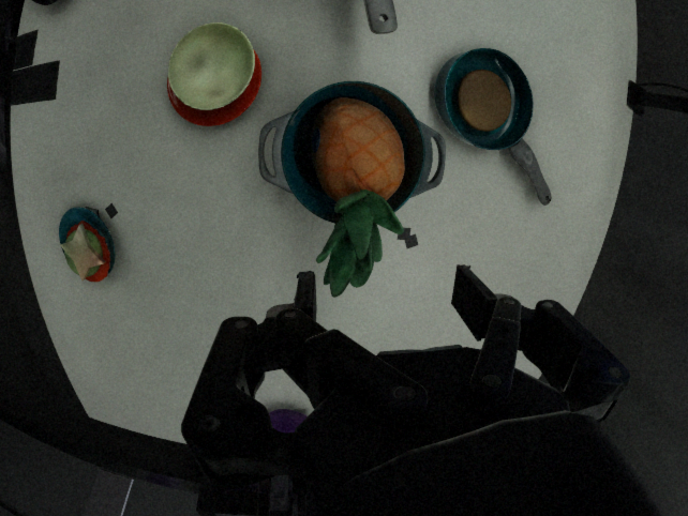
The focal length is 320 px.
> what is distance of the small frying pan @ [516, 77] to the camera
(Unit: centimeters)
Approximately 27.7 centimetres.
> Along the viewing direction, how far away is the pale green bowl @ [212, 75]? (Unit: centimeters)
Approximately 25.4 centimetres.
> Of the pineapple plush toy @ [364, 163] and the toy vegetable slice @ [98, 245], which lies nearer to the camera?
The pineapple plush toy.
